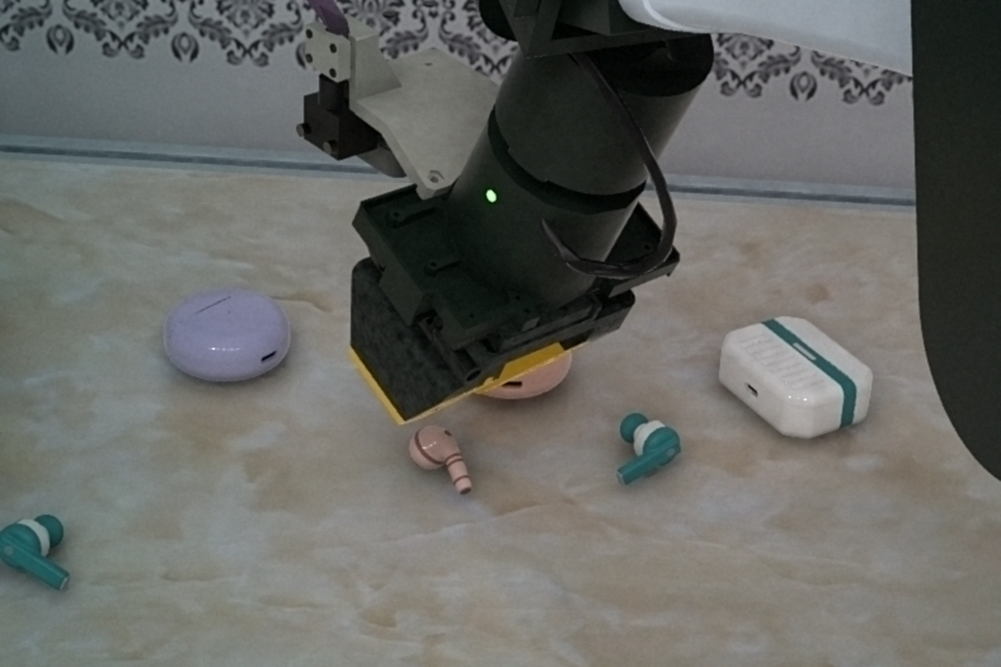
**What's the minimum gripper opening that fits around the purple charging case near (240, 316)? No need to be exact. Don't use digits.**
two inches

**how far away is the purple charging case near (240, 316) from the camera in this shot
No need to be exact. Don't use digits.**
thirty-five inches

**In three-dimensional space, how far apart are the purple charging case near (240, 316) and the white charging case near (774, 380)? No need to be exact. Don't use digits.**
nine inches

**Estimate the camera's range to the white charging case near (774, 380). No need to be exact. Don't use digits.**
thirty-four inches

